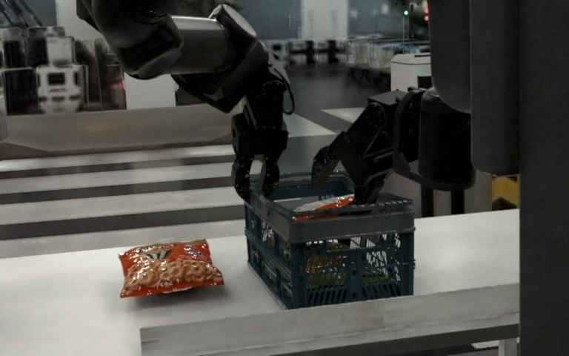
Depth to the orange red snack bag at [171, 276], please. 1.276 m from the camera.
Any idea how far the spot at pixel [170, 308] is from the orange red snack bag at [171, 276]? Roughly 0.053 m in a straight line.
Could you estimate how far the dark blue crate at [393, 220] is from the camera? I'd estimate 1.179 m.
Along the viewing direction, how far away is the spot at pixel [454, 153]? Looks like 0.978 m.
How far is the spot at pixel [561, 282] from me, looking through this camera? About 0.583 m from the camera.
